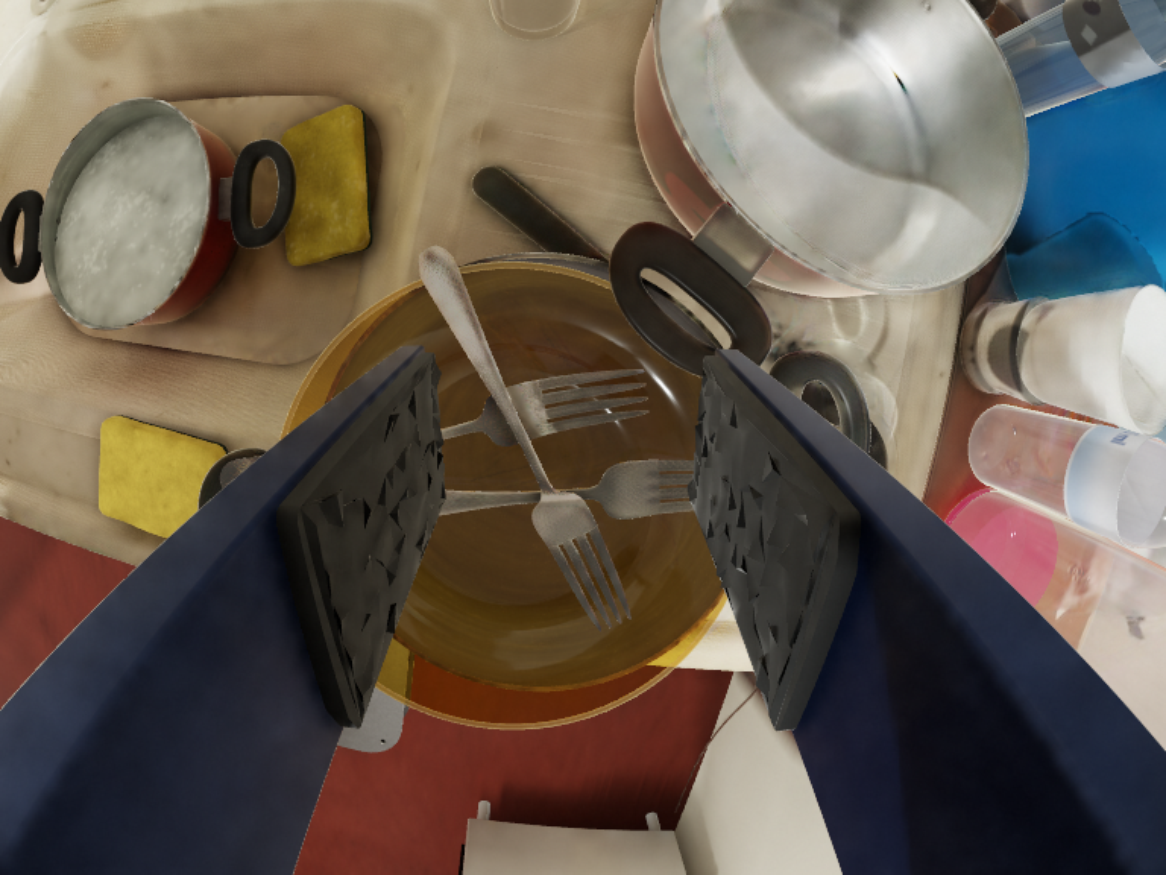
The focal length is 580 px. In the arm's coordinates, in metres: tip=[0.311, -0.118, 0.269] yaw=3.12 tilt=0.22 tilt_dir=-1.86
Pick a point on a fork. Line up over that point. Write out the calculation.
Fork: at (457, 309)
Where the gripper would land: (545, 366)
Error right in the picture ≈ -0.038 m
Error up in the picture ≈ 0.026 m
Picture right, in the arm's axes = (cos(yaw), sin(yaw)) = (cos(3.12), sin(3.12)) = (-1.000, 0.022)
Picture up, in the arm's axes = (-sin(yaw), cos(yaw)) = (-0.022, -1.000)
Move = error right · picture right + error up · picture up = -0.038 · (-1.000, 0.022) + 0.026 · (-0.022, -1.000) = (0.037, -0.027) m
New position = tip + move = (0.311, -0.118) + (0.037, -0.027) = (0.348, -0.145) m
Length of the move = √(0.037² + (-0.027)²) = 0.046 m
Lined up before moving (within 0.02 m)? 0.046 ≥ 0.02, so no
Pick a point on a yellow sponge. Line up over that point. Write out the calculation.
Yellow sponge: at (342, 142)
Where the gripper would land: (545, 366)
Error right in the picture ≈ -0.153 m
Error up in the picture ≈ 0.165 m
Picture right, in the arm's axes = (cos(yaw), sin(yaw)) = (cos(3.12), sin(3.12)) = (-1.000, 0.022)
Picture up, in the arm's axes = (-sin(yaw), cos(yaw)) = (-0.022, -1.000)
Move = error right · picture right + error up · picture up = -0.153 · (-1.000, 0.022) + 0.165 · (-0.022, -1.000) = (0.149, -0.168) m
New position = tip + move = (0.311, -0.118) + (0.149, -0.168) = (0.460, -0.286) m
Length of the move = √(0.149² + (-0.168)²) = 0.225 m
Lined up before moving (within 0.02 m)? 0.225 ≥ 0.02, so no
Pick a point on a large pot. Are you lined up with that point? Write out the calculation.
Large pot: at (759, 157)
Where the gripper would land: (545, 366)
Error right in the picture ≈ 0.133 m
Error up in the picture ≈ 0.134 m
Picture right, in the arm's axes = (cos(yaw), sin(yaw)) = (cos(3.12), sin(3.12)) = (-1.000, 0.022)
Picture up, in the arm's axes = (-sin(yaw), cos(yaw)) = (-0.022, -1.000)
Move = error right · picture right + error up · picture up = 0.133 · (-1.000, 0.022) + 0.134 · (-0.022, -1.000) = (-0.136, -0.131) m
New position = tip + move = (0.311, -0.118) + (-0.136, -0.131) = (0.175, -0.249) m
Length of the move = √((-0.136)² + (-0.131)²) = 0.189 m
Lined up (within 0.02 m)? 0.189 ≥ 0.02, so no
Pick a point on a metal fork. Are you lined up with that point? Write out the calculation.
Metal fork: at (618, 495)
Where the gripper would land: (545, 366)
Error right in the picture ≈ 0.031 m
Error up in the picture ≈ -0.055 m
Picture right, in the arm's axes = (cos(yaw), sin(yaw)) = (cos(3.12), sin(3.12)) = (-1.000, 0.022)
Picture up, in the arm's axes = (-sin(yaw), cos(yaw)) = (-0.022, -1.000)
Move = error right · picture right + error up · picture up = 0.031 · (-1.000, 0.022) + (-0.055) · (-0.022, -1.000) = (-0.030, 0.056) m
New position = tip + move = (0.311, -0.118) + (-0.030, 0.056) = (0.281, -0.062) m
Length of the move = √((-0.030)² + 0.056²) = 0.064 m
Lined up (within 0.02 m)? 0.064 ≥ 0.02, so no
